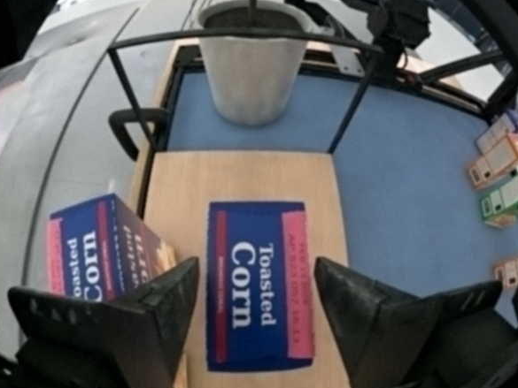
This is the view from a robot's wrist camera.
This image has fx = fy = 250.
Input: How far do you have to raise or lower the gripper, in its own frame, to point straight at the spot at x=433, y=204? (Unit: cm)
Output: down: 1.6 cm
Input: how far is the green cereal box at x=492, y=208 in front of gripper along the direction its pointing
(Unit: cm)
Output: roughly 14.9 cm
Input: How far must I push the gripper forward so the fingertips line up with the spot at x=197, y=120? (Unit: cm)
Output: roughly 26.1 cm
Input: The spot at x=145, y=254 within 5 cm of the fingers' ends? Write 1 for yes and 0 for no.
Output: 0
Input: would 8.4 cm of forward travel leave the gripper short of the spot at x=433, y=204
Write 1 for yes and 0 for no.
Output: 1
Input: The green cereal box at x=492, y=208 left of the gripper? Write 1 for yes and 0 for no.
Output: 0
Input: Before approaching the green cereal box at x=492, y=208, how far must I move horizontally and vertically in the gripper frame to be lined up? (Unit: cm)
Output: right: 40.8 cm; down: 1.0 cm
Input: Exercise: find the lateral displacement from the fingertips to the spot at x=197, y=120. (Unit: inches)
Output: left: 2.7 in
